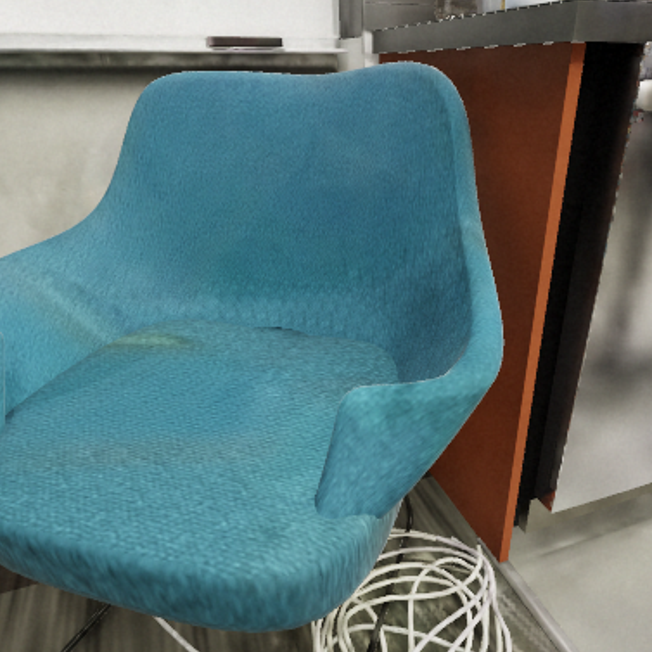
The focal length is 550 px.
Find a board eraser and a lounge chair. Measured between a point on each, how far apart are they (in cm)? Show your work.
Board eraser: at (246, 42), depth ~ 107.7 cm
Lounge chair: at (293, 255), depth ~ 94.5 cm
Offset across the image ~ 45.7 cm
Depth offset = 107.7 - 94.5 = 13.2 cm
Total distance = sqrt(offset across the image**2 + depth offset**2) = sqrt(45.7**2 + 13.2**2) = 47.6 cm
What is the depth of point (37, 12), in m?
0.983
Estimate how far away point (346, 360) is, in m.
0.794
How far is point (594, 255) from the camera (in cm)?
75.0
